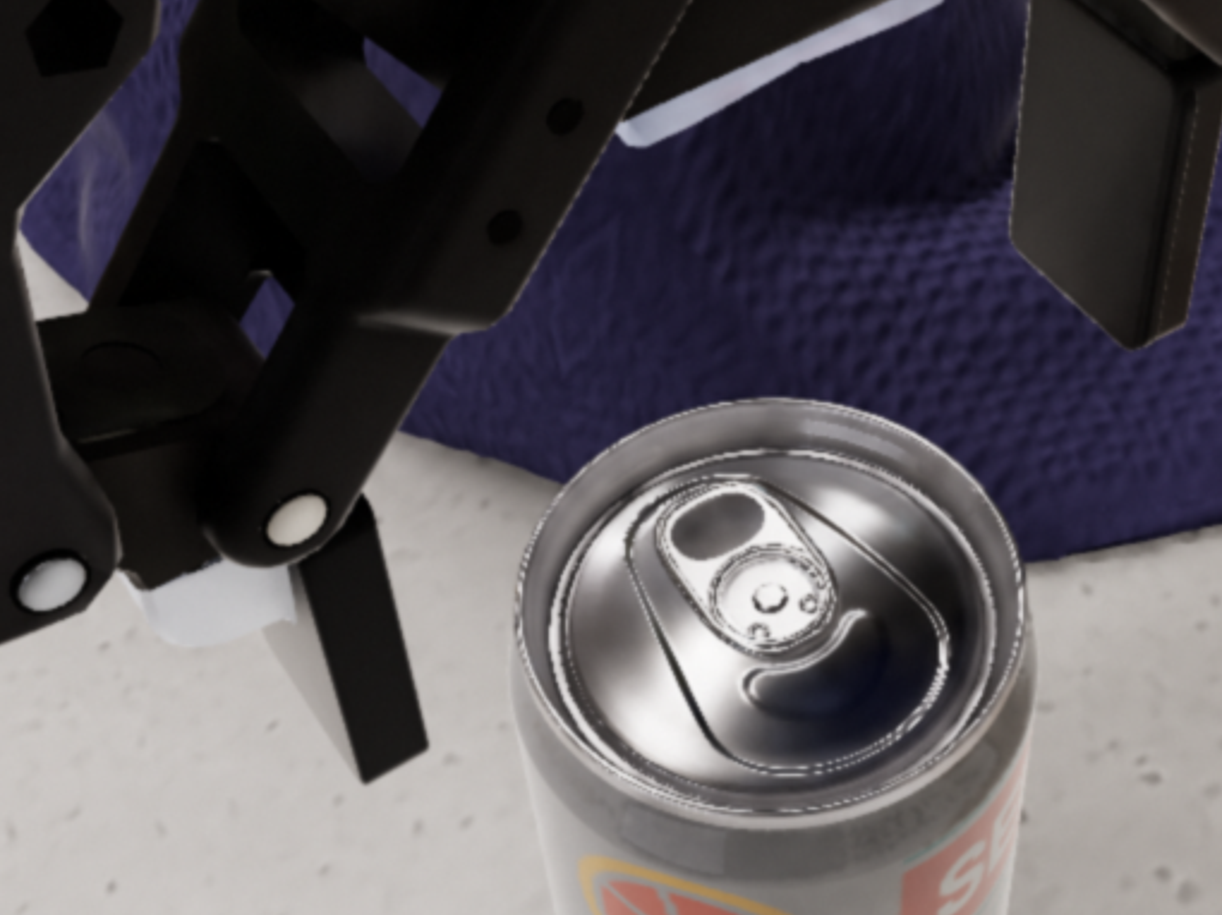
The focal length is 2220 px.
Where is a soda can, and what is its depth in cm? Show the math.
Position in the image: (679, 602)
Edge pixels: (522, 762), (1017, 824)
Size in pixels = sqrt((1017 - 522)^2 + (824 - 762)^2) = 499 px
True size: about 5.4 cm
Distance = focal length * true size / size in pixels = 2220 * 5.4 / 499 = 24.0 cm
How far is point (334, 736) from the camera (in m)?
0.203
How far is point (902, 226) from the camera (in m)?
0.364
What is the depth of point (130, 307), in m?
0.171
